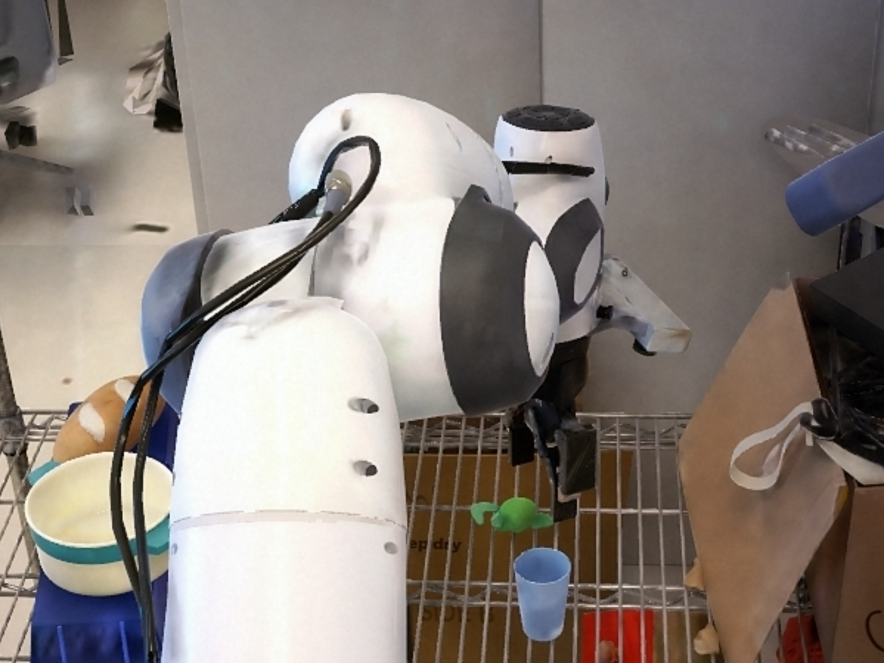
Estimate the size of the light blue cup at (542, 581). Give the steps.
True size ≈ 8.2 cm
Opposite edges: (542, 548), (542, 640)
Size in the image = 640 - 548 = 92 px
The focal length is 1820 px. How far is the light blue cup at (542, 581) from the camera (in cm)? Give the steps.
Depth = focal length · true size / size in the image = 1820 · 8.2 / 92 = 162.2 cm
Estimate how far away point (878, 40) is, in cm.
227.6
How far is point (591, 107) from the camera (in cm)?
237.4
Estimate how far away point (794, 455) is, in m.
1.544
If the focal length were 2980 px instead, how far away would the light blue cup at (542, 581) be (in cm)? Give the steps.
Depth = focal length · true size / size in the image = 2980 · 8.2 / 92 = 265.6 cm
